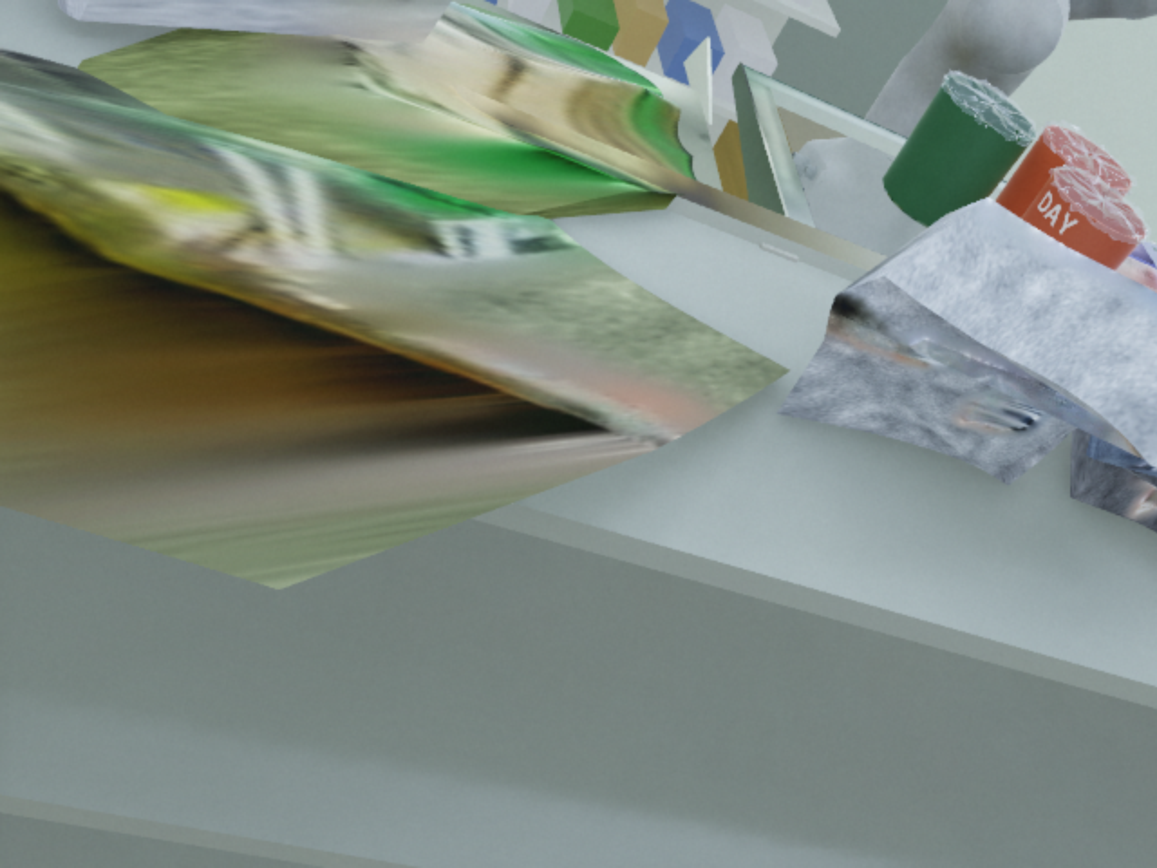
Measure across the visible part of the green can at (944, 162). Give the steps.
True span ≈ 11.2 cm
Endpoints: (903, 211), (1003, 93)
Span in the image = √((1003 - 903)² + (211 - 93)²) = 155 px
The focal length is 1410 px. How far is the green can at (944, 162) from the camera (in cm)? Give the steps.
Distance from the camera = focal length × true span / span in the image = 1410 × 11.2 / 155 = 101.9 cm
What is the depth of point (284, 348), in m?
0.517
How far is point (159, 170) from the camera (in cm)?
59.1
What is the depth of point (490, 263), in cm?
69.5
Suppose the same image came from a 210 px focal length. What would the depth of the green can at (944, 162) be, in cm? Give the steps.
Distance from the camera = focal length × true span / span in the image = 210 × 11.2 / 155 = 15.2 cm
